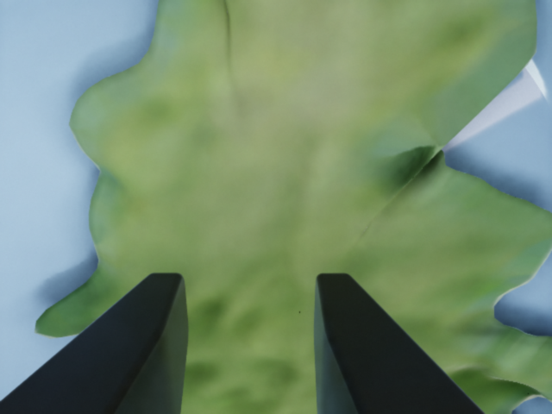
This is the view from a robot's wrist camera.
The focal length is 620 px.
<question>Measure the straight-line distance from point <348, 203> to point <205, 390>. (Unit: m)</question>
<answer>0.053 m</answer>
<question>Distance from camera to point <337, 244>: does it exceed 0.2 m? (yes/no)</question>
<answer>no</answer>
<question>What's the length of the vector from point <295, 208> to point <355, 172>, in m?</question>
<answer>0.013 m</answer>
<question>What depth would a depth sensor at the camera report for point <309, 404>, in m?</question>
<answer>0.136 m</answer>
